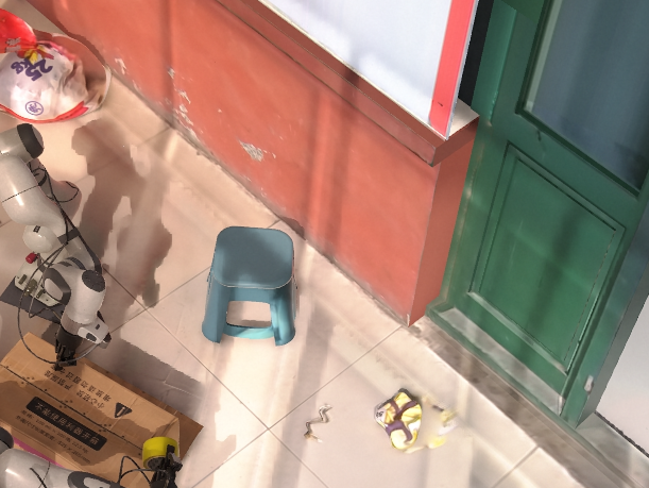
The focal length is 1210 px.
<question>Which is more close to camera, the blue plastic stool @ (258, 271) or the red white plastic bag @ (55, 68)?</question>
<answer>The blue plastic stool</answer>
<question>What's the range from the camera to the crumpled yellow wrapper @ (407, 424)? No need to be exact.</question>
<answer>371 cm</answer>
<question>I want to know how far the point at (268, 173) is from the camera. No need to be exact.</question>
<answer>417 cm</answer>
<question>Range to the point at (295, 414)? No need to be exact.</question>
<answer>376 cm</answer>
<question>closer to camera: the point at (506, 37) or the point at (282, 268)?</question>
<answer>The point at (506, 37)</answer>
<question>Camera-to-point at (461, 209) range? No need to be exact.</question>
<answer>368 cm</answer>
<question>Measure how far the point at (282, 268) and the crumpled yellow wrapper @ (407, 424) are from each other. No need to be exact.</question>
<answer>62 cm</answer>
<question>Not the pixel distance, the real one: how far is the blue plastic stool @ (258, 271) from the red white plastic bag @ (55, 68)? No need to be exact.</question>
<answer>119 cm</answer>
